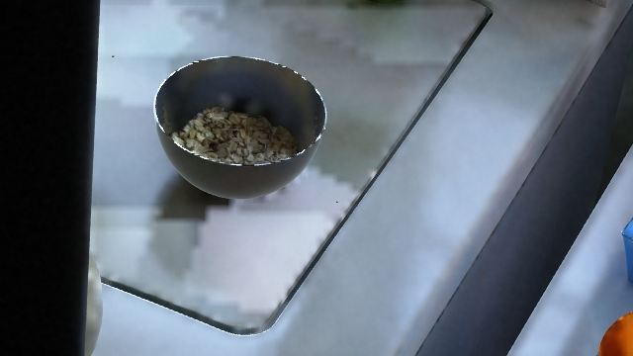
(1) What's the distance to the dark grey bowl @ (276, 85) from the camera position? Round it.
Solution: 1.5m.
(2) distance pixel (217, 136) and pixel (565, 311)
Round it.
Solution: Roughly 0.3m in a straight line.
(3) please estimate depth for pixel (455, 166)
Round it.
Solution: I'd say 1.6m.
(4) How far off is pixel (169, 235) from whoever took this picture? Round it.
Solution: Its depth is about 1.5m.
